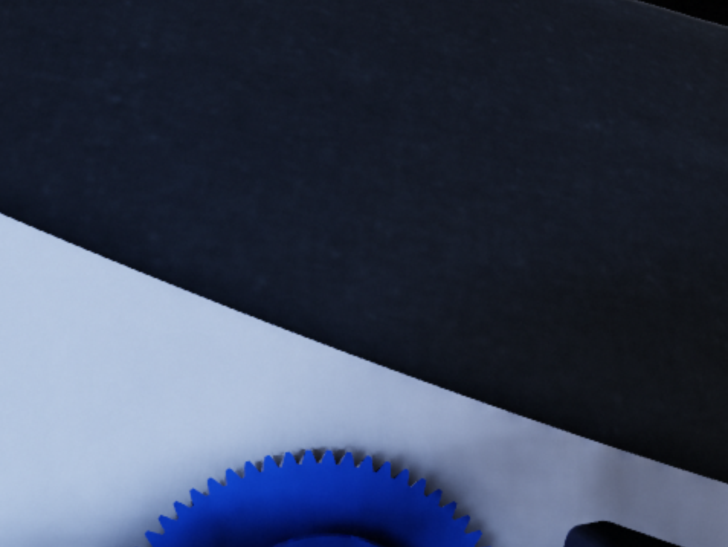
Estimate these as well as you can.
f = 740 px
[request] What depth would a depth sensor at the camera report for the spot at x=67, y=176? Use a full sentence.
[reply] The spot at x=67, y=176 is at a depth of 14.7 cm.
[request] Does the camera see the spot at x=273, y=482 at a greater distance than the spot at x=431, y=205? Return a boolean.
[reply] False
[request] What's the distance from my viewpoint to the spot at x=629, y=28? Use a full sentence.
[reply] The spot at x=629, y=28 appears at a camera distance of 19.7 cm.
